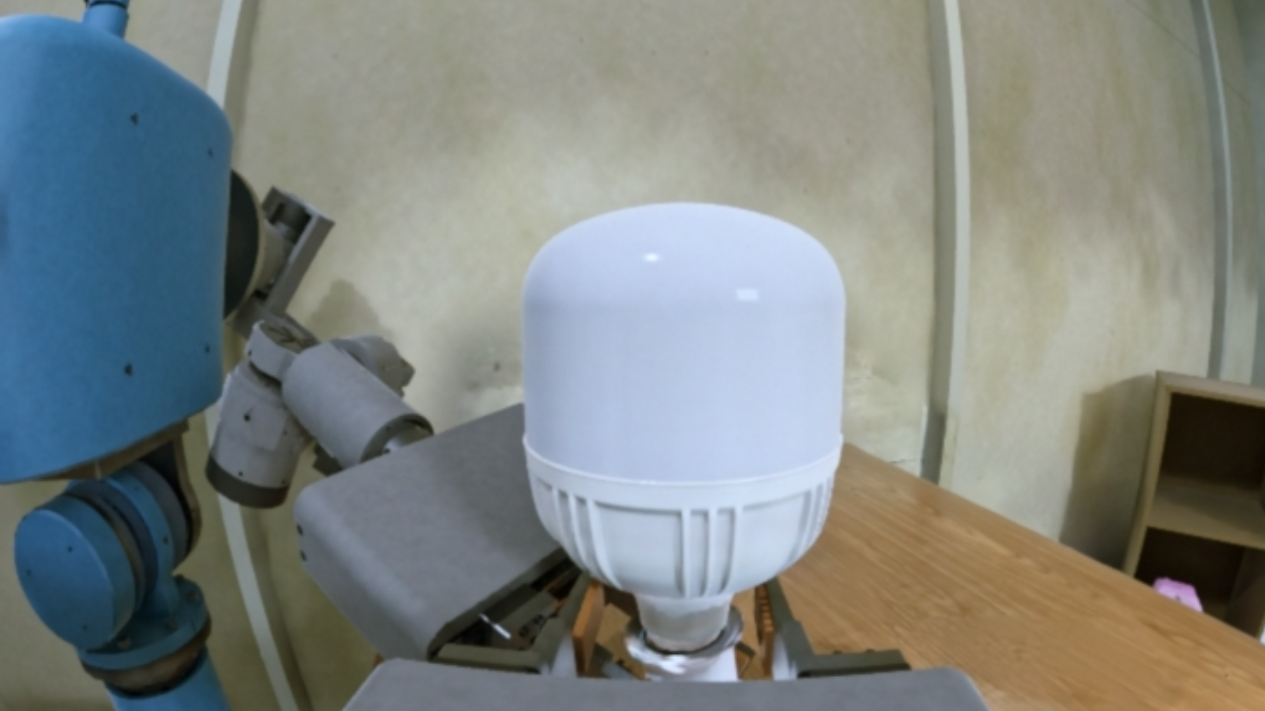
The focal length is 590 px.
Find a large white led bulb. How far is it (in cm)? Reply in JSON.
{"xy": [709, 471], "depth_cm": 13.5}
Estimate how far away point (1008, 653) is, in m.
0.40
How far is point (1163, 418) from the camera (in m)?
1.04
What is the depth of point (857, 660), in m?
0.12
